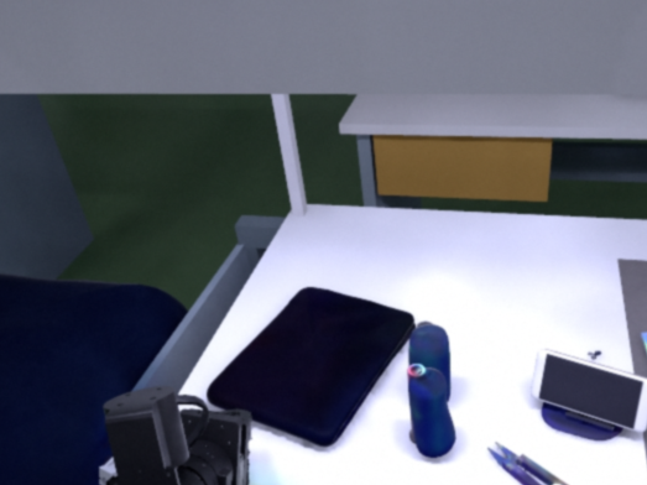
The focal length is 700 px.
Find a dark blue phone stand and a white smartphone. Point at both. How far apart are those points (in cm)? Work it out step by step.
Dark blue phone stand: pixel (552, 417), depth ~ 77.0 cm
White smartphone: pixel (629, 391), depth ~ 72.8 cm
Offset across the image ~ 7.6 cm
Depth offset = 77.0 - 72.8 = 4.2 cm
Total distance = sqrt(offset across the image**2 + depth offset**2) = sqrt(7.6**2 + 4.2**2) = 8.7 cm
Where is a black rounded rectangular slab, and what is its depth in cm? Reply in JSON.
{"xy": [308, 389], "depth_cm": 81.7}
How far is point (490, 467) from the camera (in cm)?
73.5
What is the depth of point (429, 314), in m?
0.940
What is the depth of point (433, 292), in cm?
97.7
